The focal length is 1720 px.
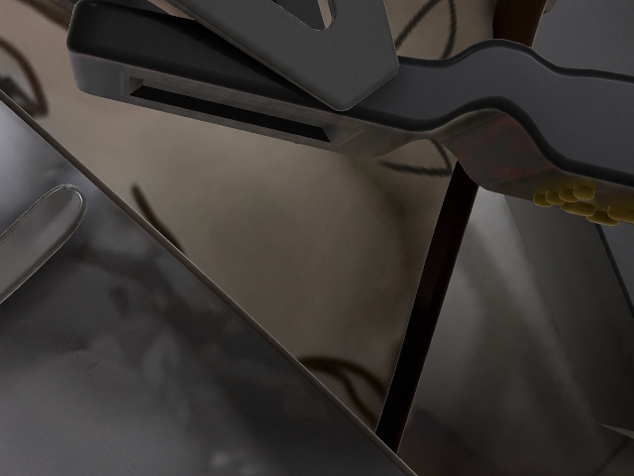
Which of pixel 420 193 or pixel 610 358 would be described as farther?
pixel 610 358

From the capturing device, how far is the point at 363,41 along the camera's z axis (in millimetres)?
325

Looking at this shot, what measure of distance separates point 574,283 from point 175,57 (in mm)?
908

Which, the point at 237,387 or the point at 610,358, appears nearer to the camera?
the point at 237,387

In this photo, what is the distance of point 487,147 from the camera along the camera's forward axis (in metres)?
0.370

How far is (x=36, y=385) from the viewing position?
538 millimetres

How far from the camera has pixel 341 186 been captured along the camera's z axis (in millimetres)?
799

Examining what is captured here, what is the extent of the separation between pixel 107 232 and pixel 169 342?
4.0cm

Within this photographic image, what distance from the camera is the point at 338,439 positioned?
1.797ft

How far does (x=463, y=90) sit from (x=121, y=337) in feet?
0.776

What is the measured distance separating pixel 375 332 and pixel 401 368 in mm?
64

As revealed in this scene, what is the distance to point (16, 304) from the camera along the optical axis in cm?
53.8

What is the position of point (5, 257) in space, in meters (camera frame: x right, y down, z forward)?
(-0.097, 0.006, 0.533)

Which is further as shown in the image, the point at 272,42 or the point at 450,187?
the point at 450,187

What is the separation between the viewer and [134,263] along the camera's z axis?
543 millimetres

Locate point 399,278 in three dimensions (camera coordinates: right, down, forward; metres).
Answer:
(0.039, 0.019, 0.812)

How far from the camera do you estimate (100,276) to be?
0.542 meters
